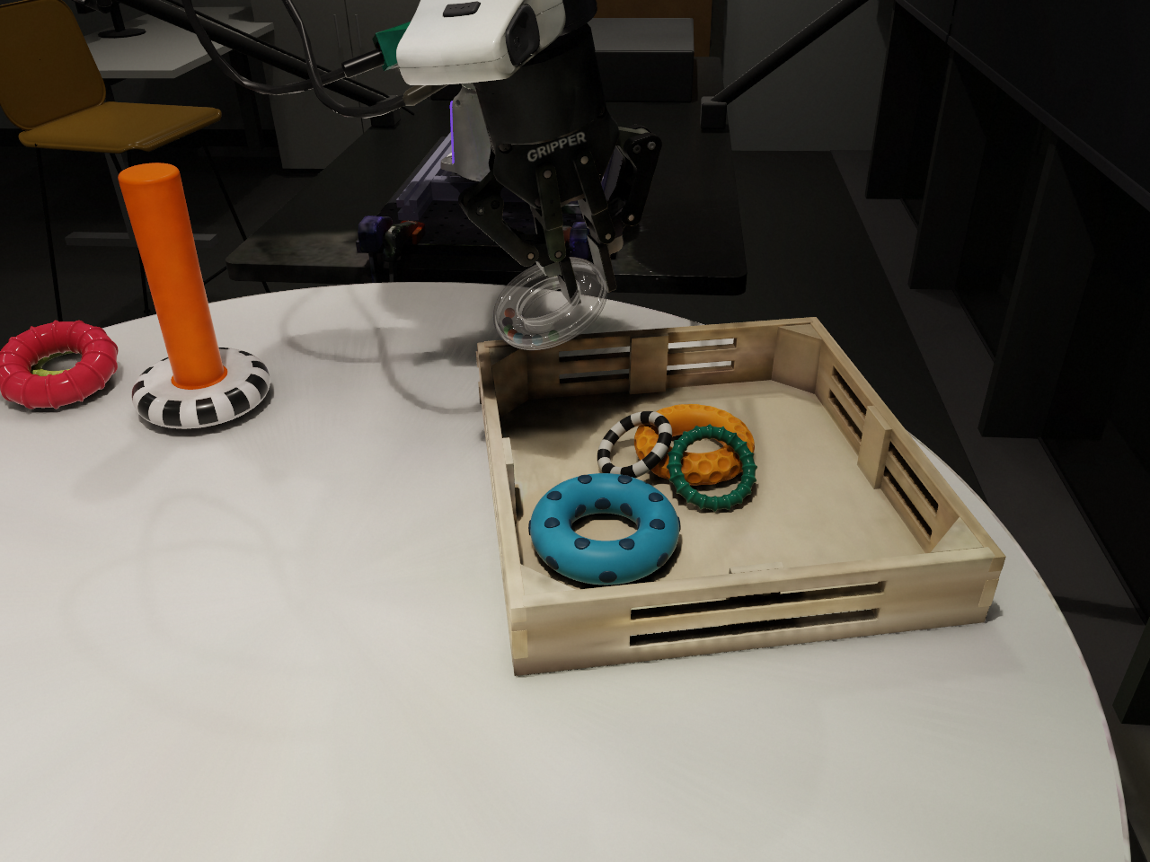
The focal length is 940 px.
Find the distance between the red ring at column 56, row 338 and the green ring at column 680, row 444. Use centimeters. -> 53.7 cm
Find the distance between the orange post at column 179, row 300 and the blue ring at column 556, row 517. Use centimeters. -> 33.8 cm
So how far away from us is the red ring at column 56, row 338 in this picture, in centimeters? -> 79.1 cm
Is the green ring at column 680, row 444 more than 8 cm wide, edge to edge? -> Nope
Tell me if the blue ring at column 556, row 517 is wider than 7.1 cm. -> Yep
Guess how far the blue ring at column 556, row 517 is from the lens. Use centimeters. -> 59.6 cm
